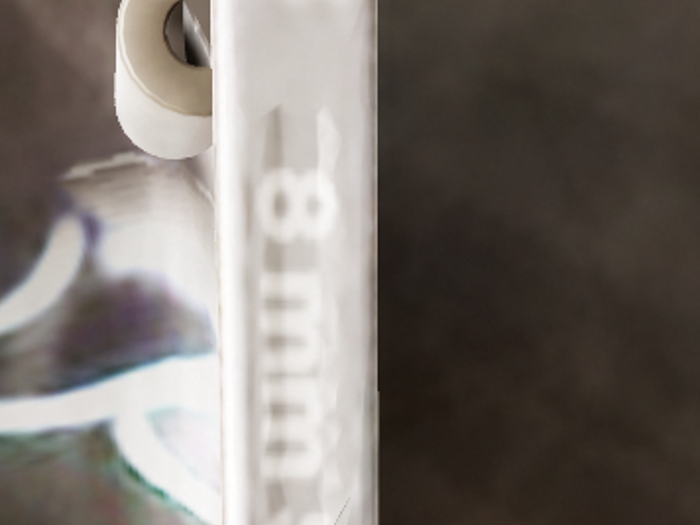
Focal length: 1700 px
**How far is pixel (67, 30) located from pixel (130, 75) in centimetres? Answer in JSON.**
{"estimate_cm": 6.2}

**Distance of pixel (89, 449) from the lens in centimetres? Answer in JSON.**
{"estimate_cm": 20.2}

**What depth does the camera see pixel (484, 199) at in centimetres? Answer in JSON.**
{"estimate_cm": 20.7}

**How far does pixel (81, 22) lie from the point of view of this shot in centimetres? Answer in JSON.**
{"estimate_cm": 19.2}

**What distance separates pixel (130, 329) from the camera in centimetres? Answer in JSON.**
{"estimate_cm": 20.0}

